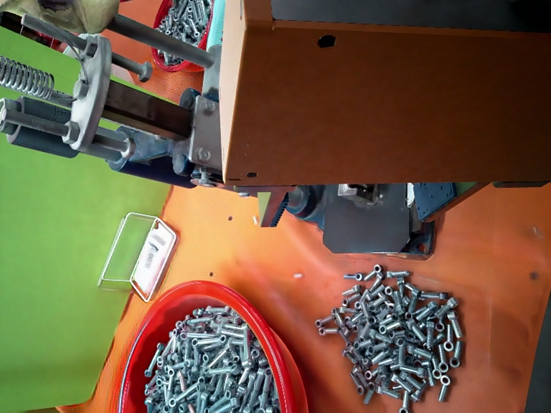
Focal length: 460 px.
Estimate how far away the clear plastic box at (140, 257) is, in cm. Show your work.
Actual span ≈ 13.7 cm
Endpoints: (130, 281), (158, 218)
Apparent span = √((158 - 130)² + (281 - 218)²) = 69 px
Distance from the camera = focal length × actual span / apparent span = 460 × 13.7 / 69 = 91.3 cm
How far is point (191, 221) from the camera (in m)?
0.813
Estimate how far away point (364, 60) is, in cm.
11.2
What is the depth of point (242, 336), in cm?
56.2
